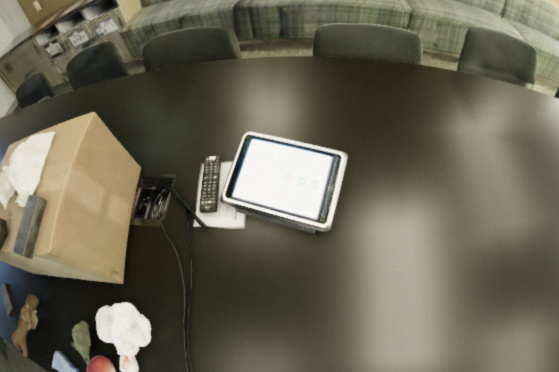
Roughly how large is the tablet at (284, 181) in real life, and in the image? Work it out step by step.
Physical span ~ 27.5 cm
Edge pixels: (230, 168), (338, 195)
Span in the image = sqrt((338 - 230)**2 + (195 - 168)**2) = 111 px
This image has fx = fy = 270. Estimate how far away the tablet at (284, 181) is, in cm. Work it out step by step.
Distance from the camera = focal length * physical span / span in the image = 270 * 27.5 / 111 = 66.9 cm
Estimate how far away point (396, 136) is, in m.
0.746
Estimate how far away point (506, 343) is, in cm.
45.9
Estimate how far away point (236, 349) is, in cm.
50.1
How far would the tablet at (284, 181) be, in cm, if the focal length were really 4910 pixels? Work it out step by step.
Distance from the camera = focal length * physical span / span in the image = 4910 * 27.5 / 111 = 1216.4 cm
